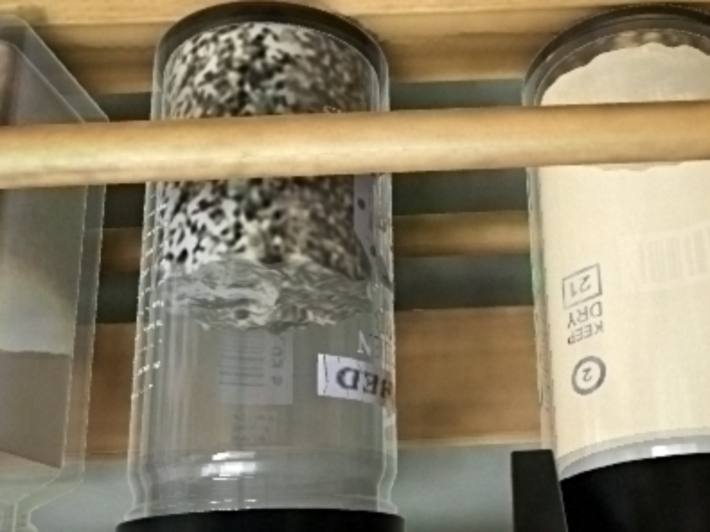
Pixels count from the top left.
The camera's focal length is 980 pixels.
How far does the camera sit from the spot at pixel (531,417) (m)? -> roughly 0.214 m
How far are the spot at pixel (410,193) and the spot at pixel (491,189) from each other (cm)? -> roughly 2.0 cm
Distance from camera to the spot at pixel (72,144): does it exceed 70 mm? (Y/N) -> Y
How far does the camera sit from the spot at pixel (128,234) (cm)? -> roughly 23.2 cm
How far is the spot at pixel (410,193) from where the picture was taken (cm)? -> roughly 24.9 cm
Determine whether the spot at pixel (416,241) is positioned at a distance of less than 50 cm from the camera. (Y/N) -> Y
